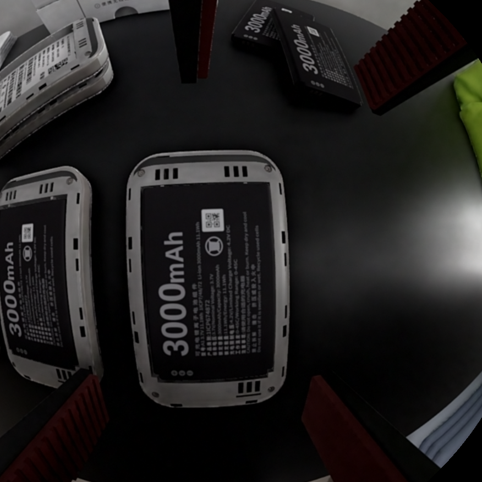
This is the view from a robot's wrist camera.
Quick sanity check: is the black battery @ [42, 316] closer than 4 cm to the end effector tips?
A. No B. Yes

A

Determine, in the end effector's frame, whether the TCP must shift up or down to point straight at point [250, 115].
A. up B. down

A

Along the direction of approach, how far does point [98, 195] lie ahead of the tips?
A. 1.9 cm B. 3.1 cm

B

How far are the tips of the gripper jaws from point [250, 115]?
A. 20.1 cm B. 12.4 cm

B

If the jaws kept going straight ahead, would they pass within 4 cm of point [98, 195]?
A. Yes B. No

B

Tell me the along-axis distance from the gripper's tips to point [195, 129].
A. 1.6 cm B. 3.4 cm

B

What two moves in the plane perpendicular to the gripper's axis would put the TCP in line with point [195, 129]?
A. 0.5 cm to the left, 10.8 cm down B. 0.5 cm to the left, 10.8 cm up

B

